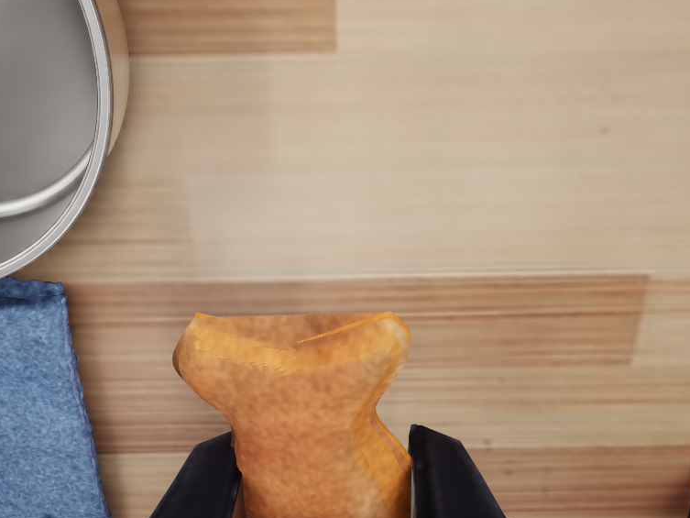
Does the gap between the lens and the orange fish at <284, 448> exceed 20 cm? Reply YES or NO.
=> NO
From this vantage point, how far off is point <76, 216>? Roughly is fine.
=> 13 cm
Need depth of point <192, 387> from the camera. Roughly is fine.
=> 12 cm
